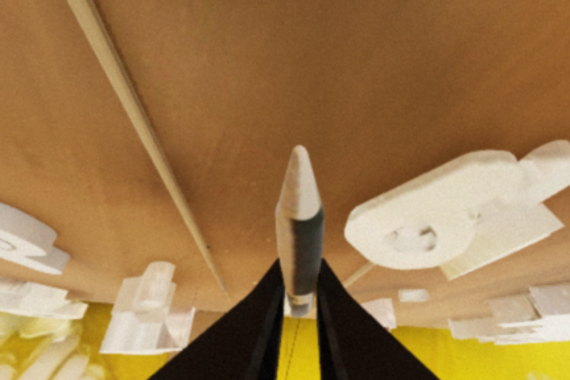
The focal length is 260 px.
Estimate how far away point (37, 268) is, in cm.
13.1
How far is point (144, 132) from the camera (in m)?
0.07
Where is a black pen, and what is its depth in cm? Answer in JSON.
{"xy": [298, 244], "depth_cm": 6.6}
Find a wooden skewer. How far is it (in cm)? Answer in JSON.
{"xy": [99, 41], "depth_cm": 4.7}
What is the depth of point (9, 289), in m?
0.17
